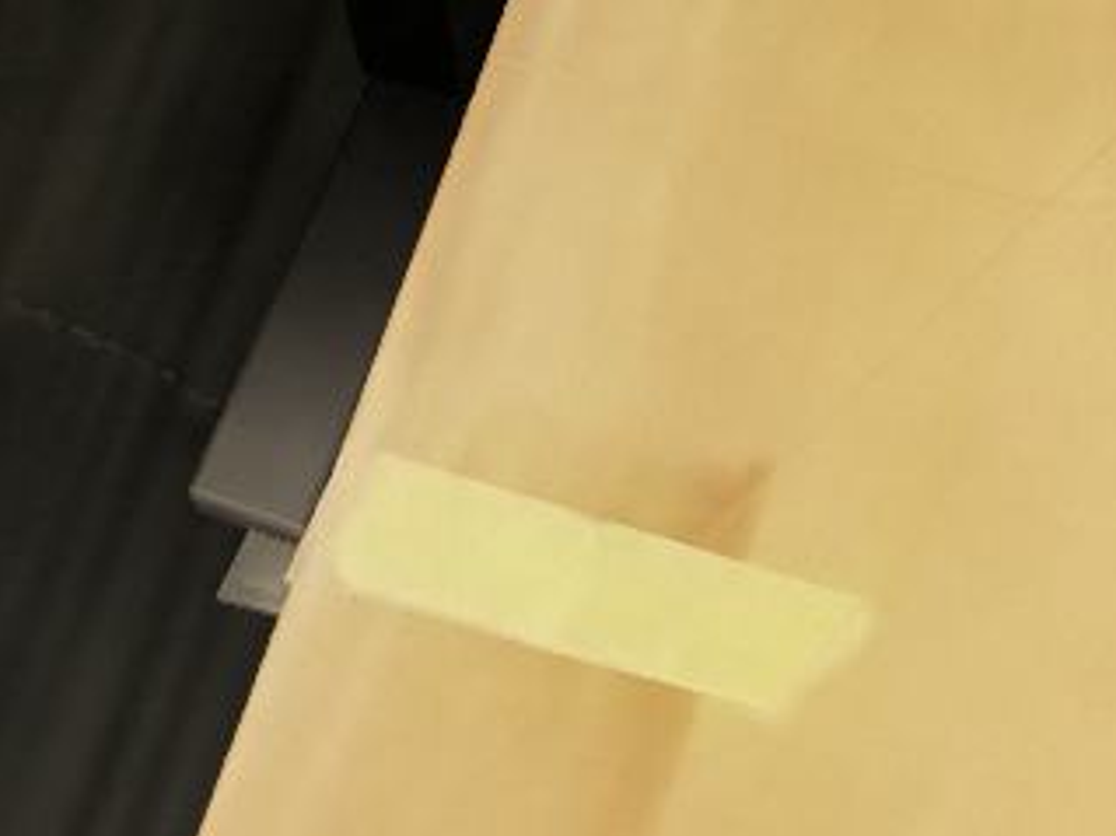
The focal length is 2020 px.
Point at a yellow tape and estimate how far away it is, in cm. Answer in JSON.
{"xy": [666, 592], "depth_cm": 33.9}
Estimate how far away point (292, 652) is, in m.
0.344
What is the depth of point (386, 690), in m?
0.341
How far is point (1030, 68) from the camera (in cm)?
35.4
